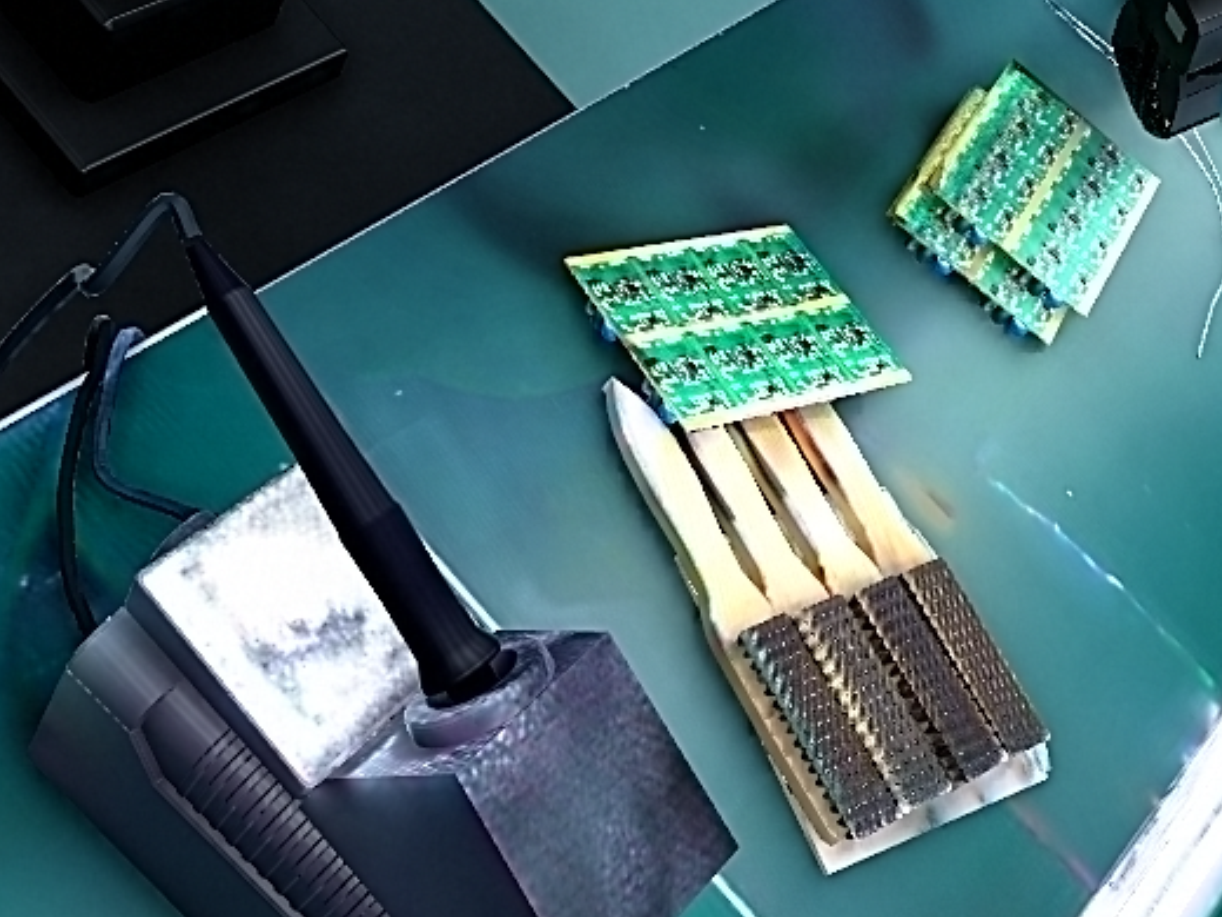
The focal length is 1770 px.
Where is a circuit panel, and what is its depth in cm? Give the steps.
Pixel: (1070, 168)
Endpoints: (963, 127), (1118, 256)
Apparent size = √((1118 - 963)² + (256 - 127)²) = 202 px
True size ≈ 9.8 cm
Depth = focal length · true size / apparent size = 1770 · 9.8 / 202 = 85.9 cm
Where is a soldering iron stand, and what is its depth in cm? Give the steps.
Pixel: (525, 840)
Endpoints: (319, 832), (556, 630)
Apparent size = √((556 - 319)² + (832 - 630)²) = 311 px
True size ≈ 8.3 cm
Depth = focal length · true size / apparent size = 1770 · 8.3 / 311 = 47.2 cm
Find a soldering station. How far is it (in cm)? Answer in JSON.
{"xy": [151, 741], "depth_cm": 48.7}
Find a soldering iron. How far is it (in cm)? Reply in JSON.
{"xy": [374, 534], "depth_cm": 44.7}
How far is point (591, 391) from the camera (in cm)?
71.3
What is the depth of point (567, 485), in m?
0.685
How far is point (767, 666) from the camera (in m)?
0.652
